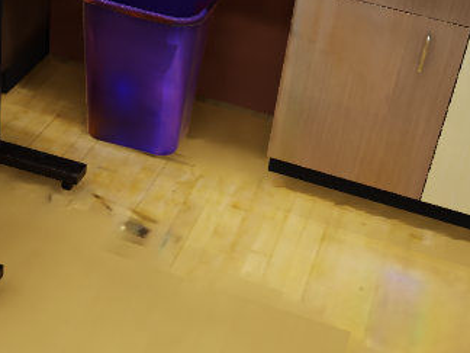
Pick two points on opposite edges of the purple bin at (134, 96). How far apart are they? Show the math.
True span ≈ 35.7 cm
Edges: (84, 45), (200, 72)
Span in pixels = √((200 - 84)² + (72 - 45)²) = 119 px
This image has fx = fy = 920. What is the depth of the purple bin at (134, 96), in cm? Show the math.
Distance from the camera = focal length × true span / span in pixels = 920 × 35.7 / 119 = 276.0 cm
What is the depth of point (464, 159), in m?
2.511
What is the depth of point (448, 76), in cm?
240.9
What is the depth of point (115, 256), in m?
2.441
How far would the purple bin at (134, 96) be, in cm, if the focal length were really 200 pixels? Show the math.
Distance from the camera = focal length × true span / span in pixels = 200 × 35.7 / 119 = 60.0 cm
